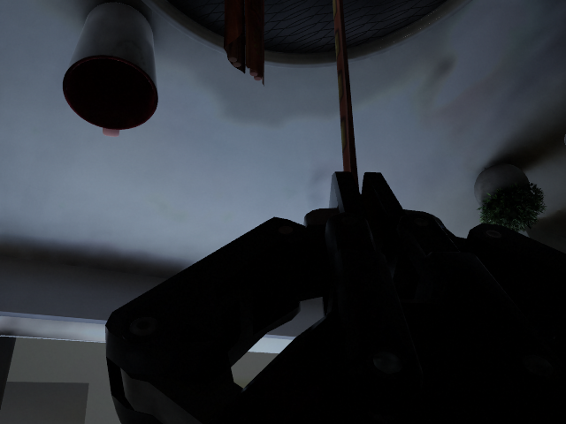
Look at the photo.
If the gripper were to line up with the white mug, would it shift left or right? Left
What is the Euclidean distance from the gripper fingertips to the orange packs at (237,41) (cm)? 13.8 centimetres
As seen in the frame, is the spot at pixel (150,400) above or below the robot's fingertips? Below
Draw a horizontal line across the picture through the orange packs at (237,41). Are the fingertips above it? No
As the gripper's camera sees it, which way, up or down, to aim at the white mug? Up
